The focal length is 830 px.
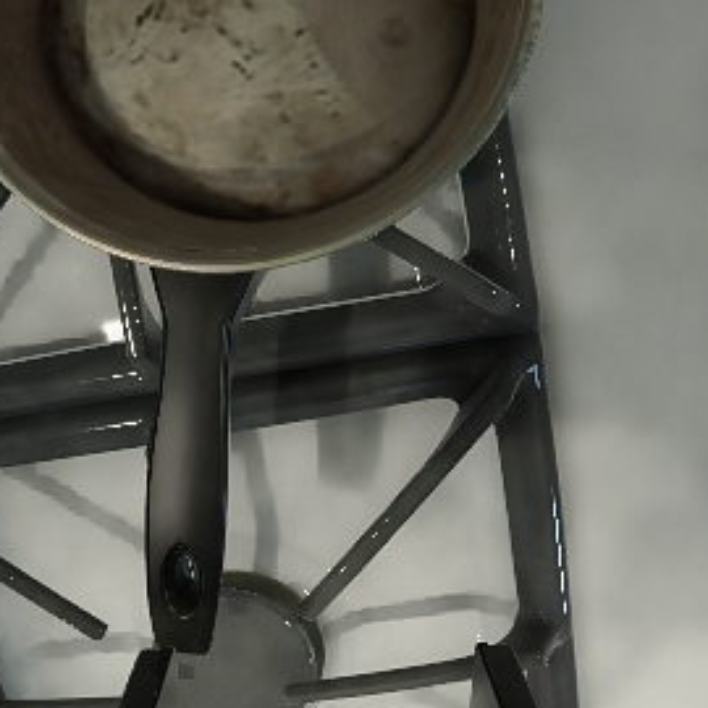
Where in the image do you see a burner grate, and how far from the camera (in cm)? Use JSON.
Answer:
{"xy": [517, 378], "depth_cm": 26.8}

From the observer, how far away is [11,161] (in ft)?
0.661

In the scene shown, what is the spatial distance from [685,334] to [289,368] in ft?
0.466

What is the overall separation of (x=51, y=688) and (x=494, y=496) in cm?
22.2

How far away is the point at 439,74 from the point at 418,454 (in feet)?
0.487

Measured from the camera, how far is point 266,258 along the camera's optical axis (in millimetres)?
198

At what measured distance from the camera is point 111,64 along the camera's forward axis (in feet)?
0.803

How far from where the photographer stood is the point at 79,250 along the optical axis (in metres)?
0.315

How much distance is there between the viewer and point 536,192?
27.6 cm

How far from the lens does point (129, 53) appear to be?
24.4 centimetres

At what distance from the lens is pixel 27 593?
0.279 meters

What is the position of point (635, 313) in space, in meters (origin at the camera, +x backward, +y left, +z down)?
(-0.282, -0.100, -0.014)

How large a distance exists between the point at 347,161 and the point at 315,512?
0.485ft

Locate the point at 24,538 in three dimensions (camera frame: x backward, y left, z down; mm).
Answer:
(-337, 143, 81)

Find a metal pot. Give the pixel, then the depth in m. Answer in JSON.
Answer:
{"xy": [274, 19], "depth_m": 0.241}

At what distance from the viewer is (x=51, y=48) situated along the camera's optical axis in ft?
0.799
